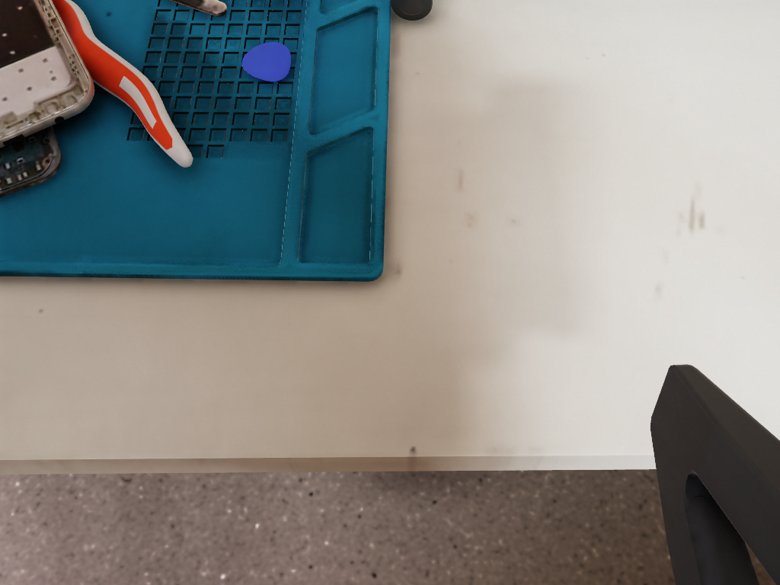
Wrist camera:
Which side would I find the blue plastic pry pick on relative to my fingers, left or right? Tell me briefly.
Left, as far as I can tell.
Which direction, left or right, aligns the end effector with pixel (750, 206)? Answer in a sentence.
It's right for pixel (750, 206).
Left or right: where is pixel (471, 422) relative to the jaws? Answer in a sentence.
The answer is right.
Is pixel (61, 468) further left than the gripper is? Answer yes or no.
yes
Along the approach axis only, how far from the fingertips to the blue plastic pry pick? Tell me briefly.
Around 0.224 m to go.
